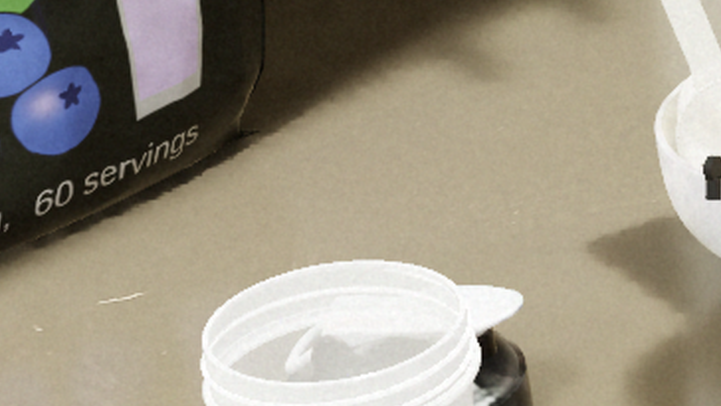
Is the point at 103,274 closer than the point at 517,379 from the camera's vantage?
No

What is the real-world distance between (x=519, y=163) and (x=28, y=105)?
22.6cm

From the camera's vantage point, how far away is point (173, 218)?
149.5 cm

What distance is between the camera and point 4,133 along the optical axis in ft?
4.746

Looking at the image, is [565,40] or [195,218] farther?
[565,40]

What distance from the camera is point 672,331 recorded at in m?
1.329

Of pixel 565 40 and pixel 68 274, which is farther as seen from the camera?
pixel 565 40

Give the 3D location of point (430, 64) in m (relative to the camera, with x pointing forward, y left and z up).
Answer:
(1.619, -0.035, 0.068)

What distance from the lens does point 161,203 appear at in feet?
4.963

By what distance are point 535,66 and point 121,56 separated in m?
0.237

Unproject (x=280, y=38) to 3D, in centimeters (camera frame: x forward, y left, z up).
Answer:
(167.7, 4.1, 8.4)

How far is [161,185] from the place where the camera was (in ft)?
5.023

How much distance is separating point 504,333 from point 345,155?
0.690 ft

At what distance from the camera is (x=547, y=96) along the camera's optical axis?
1.564 m

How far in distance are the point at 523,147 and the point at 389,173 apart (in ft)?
0.208

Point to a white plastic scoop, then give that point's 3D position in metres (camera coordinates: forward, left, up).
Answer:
(718, 109), at (1.358, -0.148, 0.038)

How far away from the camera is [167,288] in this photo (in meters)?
1.431

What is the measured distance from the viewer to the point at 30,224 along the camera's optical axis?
147.6cm
